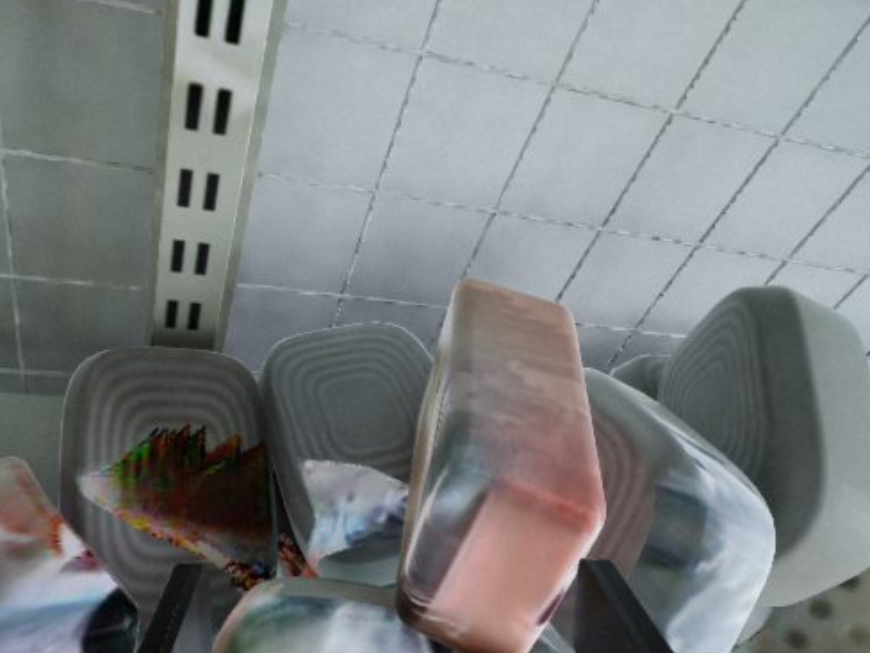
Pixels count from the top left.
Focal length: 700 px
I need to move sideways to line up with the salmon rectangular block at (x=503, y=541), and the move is 3.3 cm right.
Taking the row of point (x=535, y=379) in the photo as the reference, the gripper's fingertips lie below it.
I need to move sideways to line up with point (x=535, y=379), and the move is 4.7 cm right.
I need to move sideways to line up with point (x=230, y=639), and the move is 4.9 cm left.
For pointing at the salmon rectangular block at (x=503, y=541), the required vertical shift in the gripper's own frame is down.
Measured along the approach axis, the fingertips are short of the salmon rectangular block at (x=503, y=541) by 3.7 cm.
